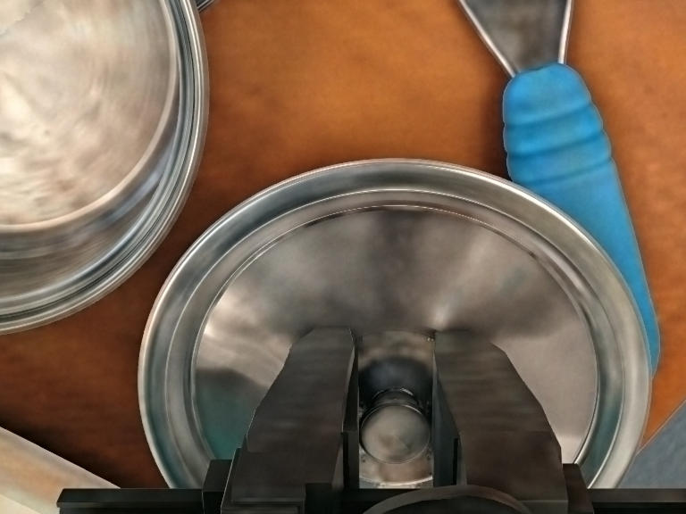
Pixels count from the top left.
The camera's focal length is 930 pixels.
From this vantage point, how far off is pixel [170, 54]? A rough figure will do. Don't use digits. Answer: Nineteen centimetres.
From this vantage point, how far off is pixel [539, 332]? A rough figure will do. Don't use digits. Answer: Seventeen centimetres.
How far away does pixel [633, 504] sit from the point where this was shot? A rough figure will do. Don't use digits. Answer: Fourteen centimetres.
In this picture, how far from the camera is pixel [201, 128]? A rough figure will do. Don't use digits. Answer: Sixteen centimetres.
Roughly how far is pixel [66, 512] from pixel [419, 236] in the actual scene? A rough figure will do. Don't use digits. Answer: Seven centimetres.
